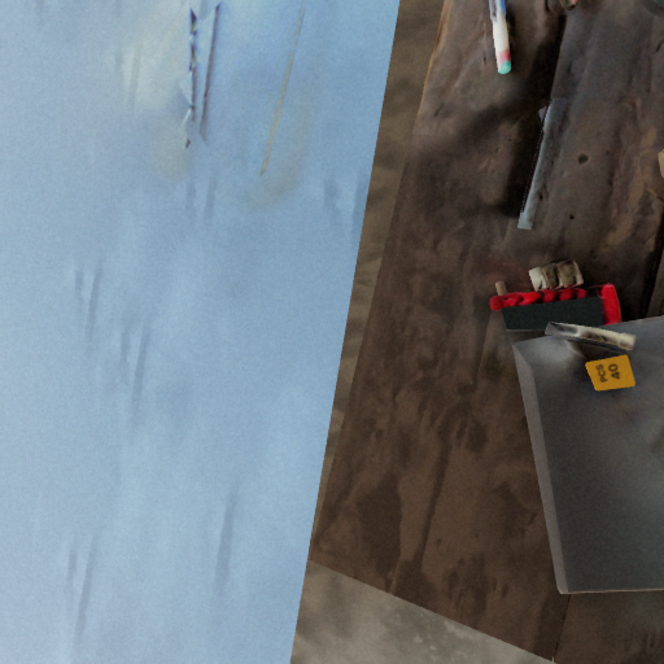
* **the surface at (560, 339) to the white marker pen at (505, 57) straight line (inches):** 15.0
* **farther from viewpoint the white marker pen at (505, 57) vs the surface at (560, 339):** white marker pen at (505, 57)
* **3D distance between the surface at (499, 9) and the flat steel file at (529, 205) (inches):** 10.4
* **the flat steel file at (529, 205) camera range (inches):** 26.2
